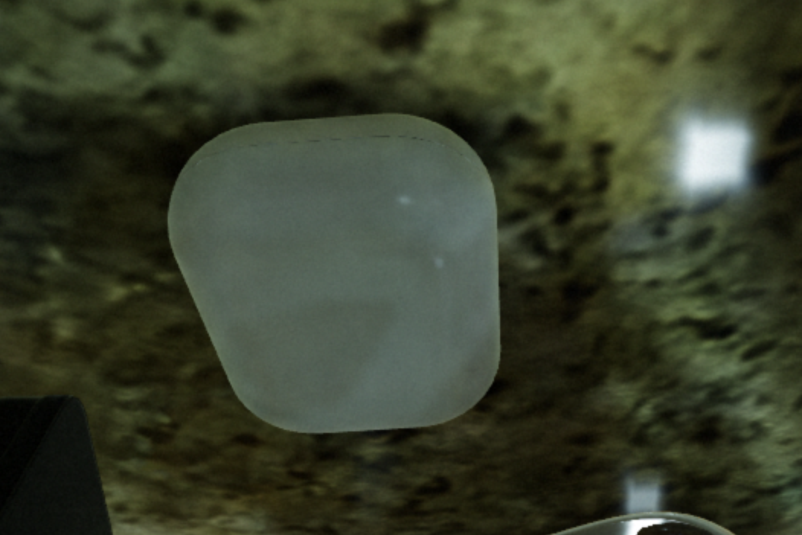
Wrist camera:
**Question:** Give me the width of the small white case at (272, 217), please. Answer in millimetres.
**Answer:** Close to 41 millimetres.

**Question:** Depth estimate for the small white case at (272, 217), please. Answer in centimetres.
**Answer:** 11 centimetres from the camera.

